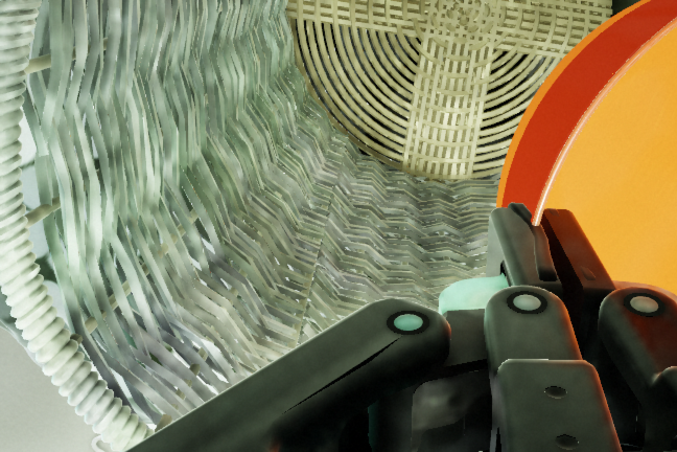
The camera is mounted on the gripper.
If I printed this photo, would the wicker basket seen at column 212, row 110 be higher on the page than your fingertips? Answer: yes
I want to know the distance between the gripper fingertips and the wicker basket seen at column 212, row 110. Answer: 7.3 inches
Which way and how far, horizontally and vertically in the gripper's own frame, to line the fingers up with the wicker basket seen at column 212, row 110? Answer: left by 3.4 inches / down by 0.7 inches
